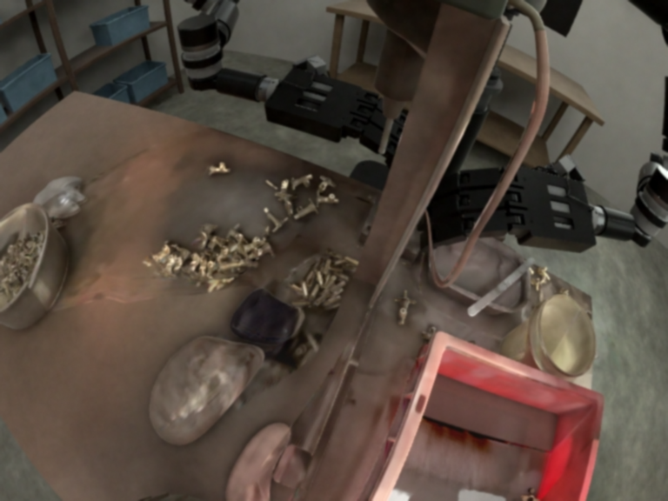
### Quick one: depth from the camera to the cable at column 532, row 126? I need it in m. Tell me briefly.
It's about 0.196 m away.

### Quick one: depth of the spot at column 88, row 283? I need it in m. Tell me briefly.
It's about 0.424 m away.

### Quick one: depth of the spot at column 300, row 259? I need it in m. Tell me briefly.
It's about 0.500 m away.

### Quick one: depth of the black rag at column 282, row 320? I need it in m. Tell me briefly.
It's about 0.411 m away.

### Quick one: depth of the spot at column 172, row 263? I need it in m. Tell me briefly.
It's about 0.460 m away.

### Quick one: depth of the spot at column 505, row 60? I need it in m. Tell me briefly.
It's about 1.384 m away.

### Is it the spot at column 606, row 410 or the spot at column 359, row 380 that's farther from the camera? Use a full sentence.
The spot at column 606, row 410 is the more distant one.

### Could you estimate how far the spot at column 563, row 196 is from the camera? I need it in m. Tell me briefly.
It's roughly 0.366 m from the lens.

